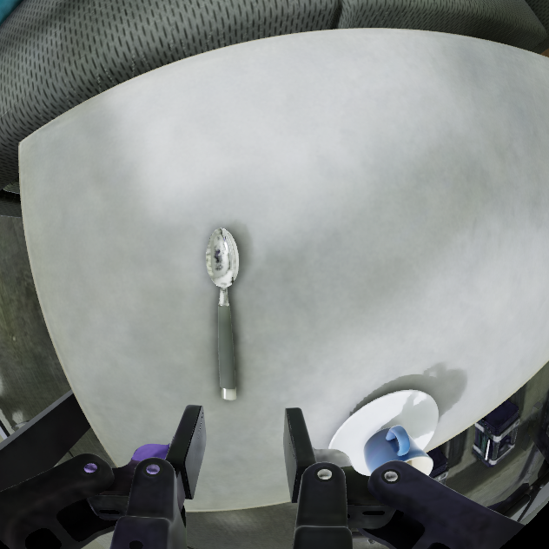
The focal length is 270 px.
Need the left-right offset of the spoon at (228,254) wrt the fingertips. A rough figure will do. left: 2 centimeters
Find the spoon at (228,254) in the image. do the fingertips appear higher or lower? lower
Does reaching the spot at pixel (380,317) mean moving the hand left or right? right
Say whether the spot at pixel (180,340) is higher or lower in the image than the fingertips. higher
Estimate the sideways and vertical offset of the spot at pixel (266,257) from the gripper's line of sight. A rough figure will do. right: 1 centimeter, then up: 7 centimeters
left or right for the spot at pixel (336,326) right
